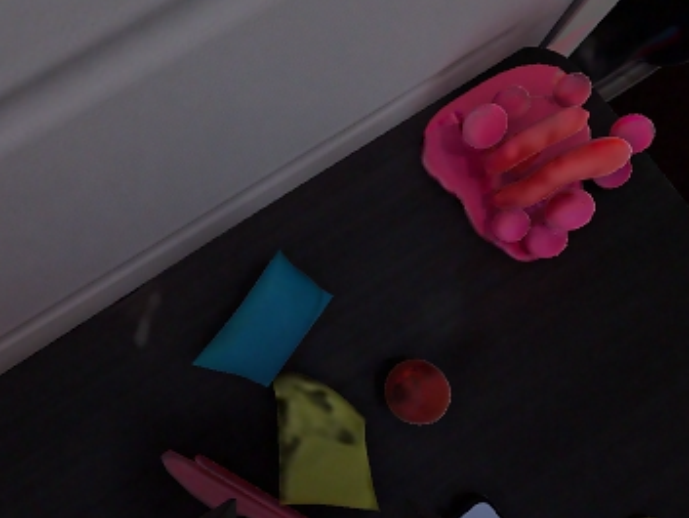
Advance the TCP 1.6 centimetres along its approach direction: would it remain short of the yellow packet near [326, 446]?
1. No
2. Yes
2
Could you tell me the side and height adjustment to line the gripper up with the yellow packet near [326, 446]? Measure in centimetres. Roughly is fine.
right 0 centimetres, up 1 centimetre
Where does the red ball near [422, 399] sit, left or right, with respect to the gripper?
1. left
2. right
2
